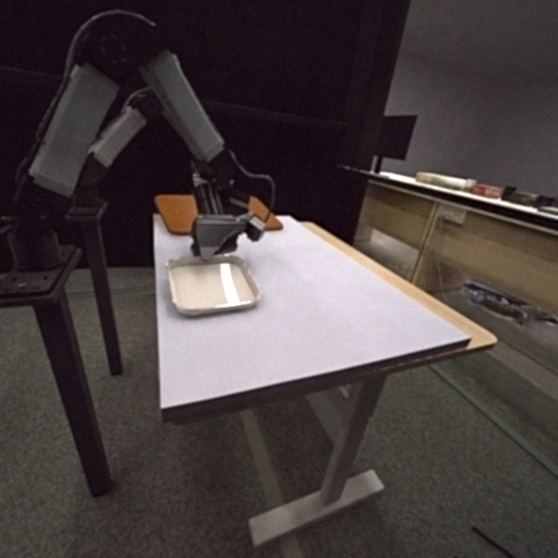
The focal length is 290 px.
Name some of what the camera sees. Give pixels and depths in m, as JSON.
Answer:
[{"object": "white rectangular tray", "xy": [193, 292], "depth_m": 0.504}]

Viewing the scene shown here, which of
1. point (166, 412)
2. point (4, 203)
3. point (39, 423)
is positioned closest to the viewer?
point (166, 412)

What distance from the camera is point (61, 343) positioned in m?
0.556

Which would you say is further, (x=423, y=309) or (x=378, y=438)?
(x=378, y=438)

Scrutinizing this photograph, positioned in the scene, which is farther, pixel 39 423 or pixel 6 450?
pixel 39 423

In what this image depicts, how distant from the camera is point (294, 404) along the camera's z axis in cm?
113.1

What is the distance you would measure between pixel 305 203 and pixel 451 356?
1779 mm

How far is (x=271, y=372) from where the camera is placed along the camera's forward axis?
14.50 inches

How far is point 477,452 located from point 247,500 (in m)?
0.837

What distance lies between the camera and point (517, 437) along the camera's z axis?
1.091 m

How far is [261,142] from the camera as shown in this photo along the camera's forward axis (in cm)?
179.1

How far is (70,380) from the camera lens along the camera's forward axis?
0.598 m

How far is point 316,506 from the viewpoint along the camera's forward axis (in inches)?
31.17

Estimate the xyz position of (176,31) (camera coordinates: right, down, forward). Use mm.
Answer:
(-494, -1193, 1377)

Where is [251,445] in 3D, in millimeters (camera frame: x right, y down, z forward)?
(-92, 559, 960)

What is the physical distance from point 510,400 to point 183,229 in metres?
1.549

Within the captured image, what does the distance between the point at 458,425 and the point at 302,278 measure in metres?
1.002

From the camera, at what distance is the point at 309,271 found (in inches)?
26.64
